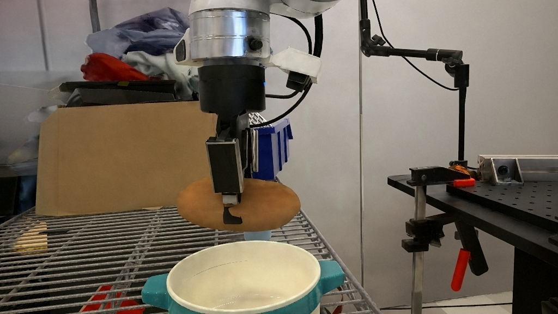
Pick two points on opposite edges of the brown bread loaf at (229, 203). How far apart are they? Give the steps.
True size ≈ 14.5 cm
Edges: (176, 201), (300, 207)
Apparent size = √((300 − 176)² + (207 − 201)²) = 124 px
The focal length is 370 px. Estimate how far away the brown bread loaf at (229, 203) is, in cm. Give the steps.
Depth = focal length × true size ÷ apparent size = 370 × 14.5 ÷ 124 = 43.3 cm
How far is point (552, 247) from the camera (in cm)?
37.7
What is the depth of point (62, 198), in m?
0.703
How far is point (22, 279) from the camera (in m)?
0.447
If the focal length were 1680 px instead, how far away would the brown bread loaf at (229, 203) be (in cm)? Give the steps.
Depth = focal length × true size ÷ apparent size = 1680 × 14.5 ÷ 124 = 196.5 cm
